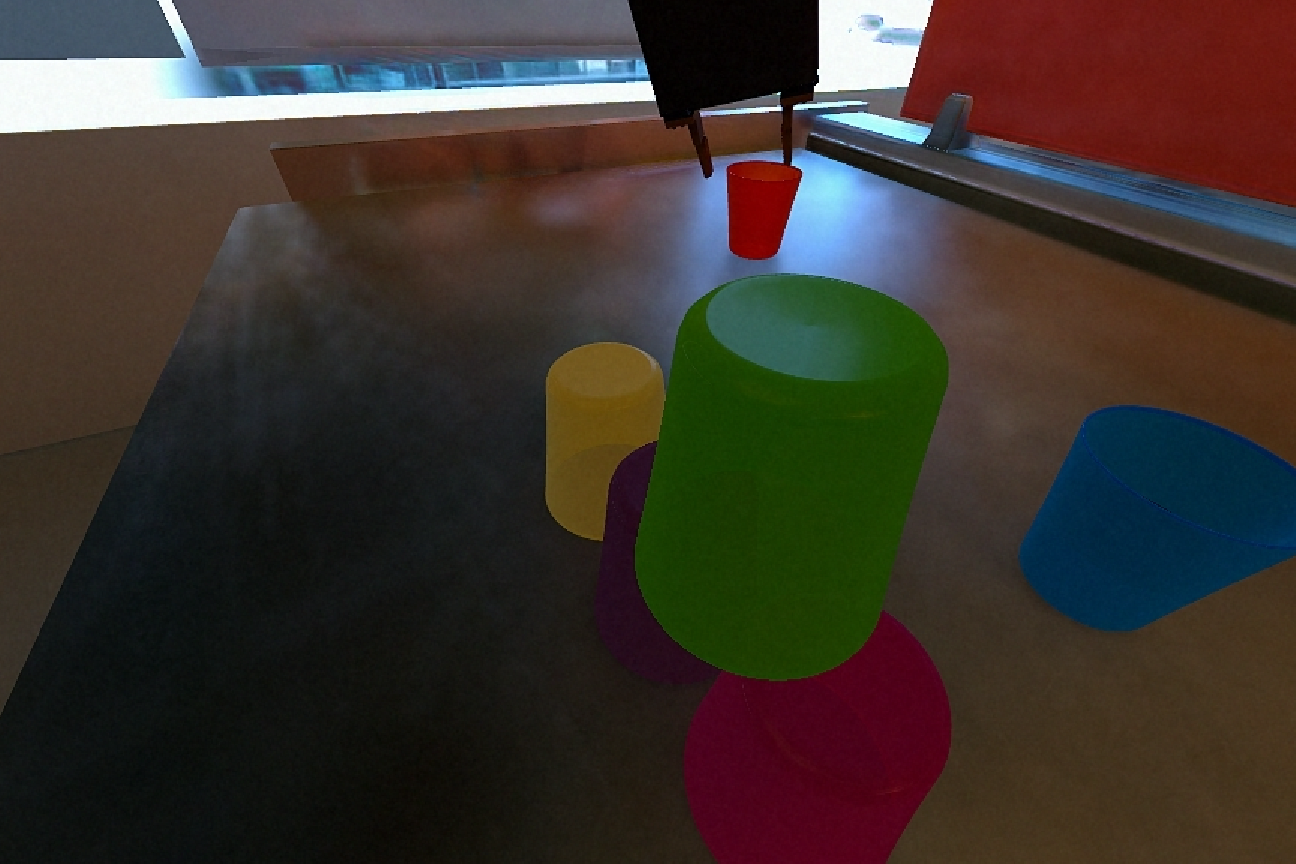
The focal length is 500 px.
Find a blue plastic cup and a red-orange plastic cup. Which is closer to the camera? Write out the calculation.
Blue plastic cup: pixel (1119, 534), depth ~ 19.8 cm
Red-orange plastic cup: pixel (776, 192), depth ~ 49.7 cm
Compare the depths: 19.8 < 49.7
Closer to the camera: blue plastic cup
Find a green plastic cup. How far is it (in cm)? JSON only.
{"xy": [750, 554], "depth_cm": 10.9}
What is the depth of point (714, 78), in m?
0.420
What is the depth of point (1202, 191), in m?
0.724
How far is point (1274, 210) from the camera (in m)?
0.661
